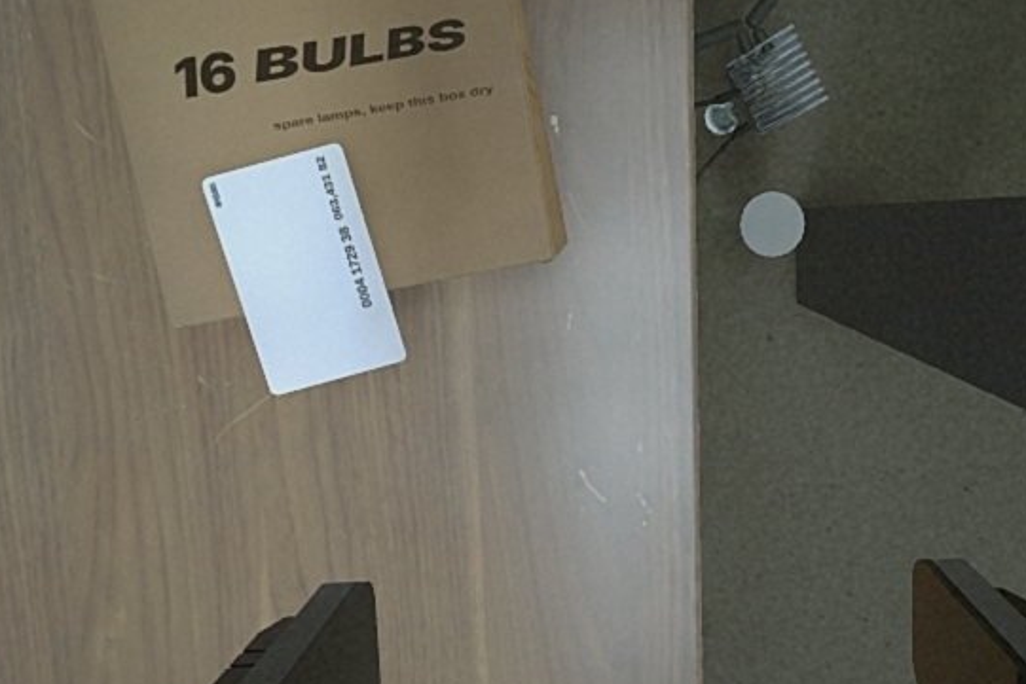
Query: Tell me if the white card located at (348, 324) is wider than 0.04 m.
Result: Yes
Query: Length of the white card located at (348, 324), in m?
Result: I make the white card located at (348, 324) about 0.085 m.
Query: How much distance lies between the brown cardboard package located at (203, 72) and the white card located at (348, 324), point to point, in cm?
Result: roughly 10.6 cm
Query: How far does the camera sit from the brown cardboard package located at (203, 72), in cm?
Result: Close to 32.5 cm.
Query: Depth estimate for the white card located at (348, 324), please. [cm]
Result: 33.6 cm.
